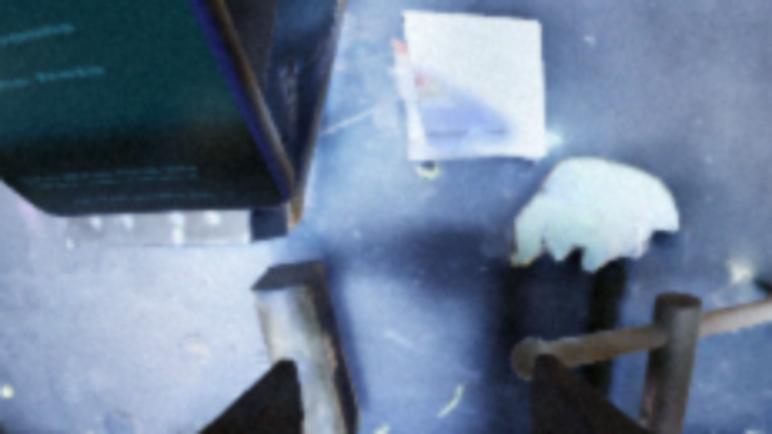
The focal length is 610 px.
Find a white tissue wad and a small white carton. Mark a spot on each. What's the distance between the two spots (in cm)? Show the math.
White tissue wad: pixel (583, 198), depth ~ 19.3 cm
Small white carton: pixel (506, 111), depth ~ 18.3 cm
Gap across the image ~ 3.7 cm
Depth gap = 19.3 - 18.3 = 1.0 cm
Total distance = sqrt(gap across the image**2 + depth gap**2) = sqrt(3.7**2 + 1.0**2) = 3.8 cm
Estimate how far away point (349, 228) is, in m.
0.209
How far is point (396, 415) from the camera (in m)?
0.225
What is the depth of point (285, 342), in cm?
18.0
